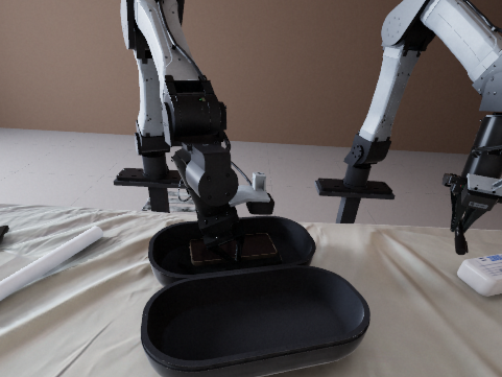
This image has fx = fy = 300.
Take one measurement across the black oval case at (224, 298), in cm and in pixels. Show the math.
Actual size: about 29.4 cm
Endpoints: (141, 315), (340, 275)
Size in the image = sqrt((340 - 141)^2 + (315 - 275)^2) = 203 px
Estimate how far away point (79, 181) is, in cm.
204.8
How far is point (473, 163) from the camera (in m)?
0.524
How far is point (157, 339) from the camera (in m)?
0.397
